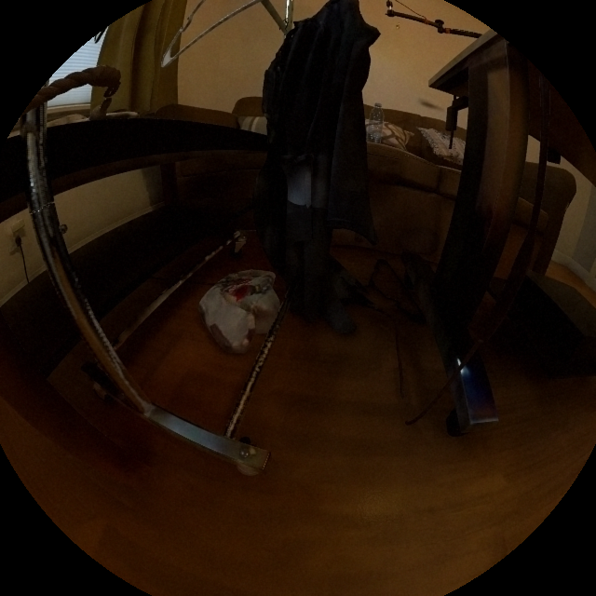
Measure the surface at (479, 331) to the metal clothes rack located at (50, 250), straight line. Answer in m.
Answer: 0.90 metres
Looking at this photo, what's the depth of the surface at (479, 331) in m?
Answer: 0.55 metres
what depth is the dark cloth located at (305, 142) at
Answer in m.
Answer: 0.41 metres
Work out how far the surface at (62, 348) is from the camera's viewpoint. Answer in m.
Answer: 0.17 metres
